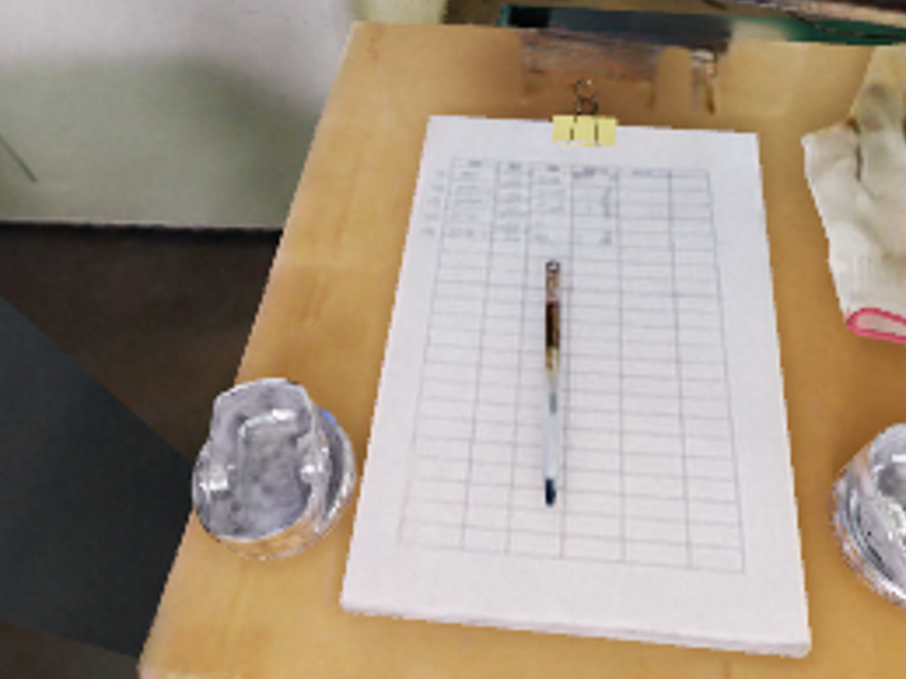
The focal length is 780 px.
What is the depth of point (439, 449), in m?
0.40
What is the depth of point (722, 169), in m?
0.49
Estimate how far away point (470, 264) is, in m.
0.46
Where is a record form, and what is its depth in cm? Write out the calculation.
Pixel: (645, 446)
Edges: (385, 353), (783, 392)
Span in the image = sqrt((783 - 385)^2 + (392 - 353)^2) = 400 px
Physical span ≈ 21.3 cm
Depth = focal length * physical span / span in the image = 780 * 21.3 / 400 = 41.5 cm
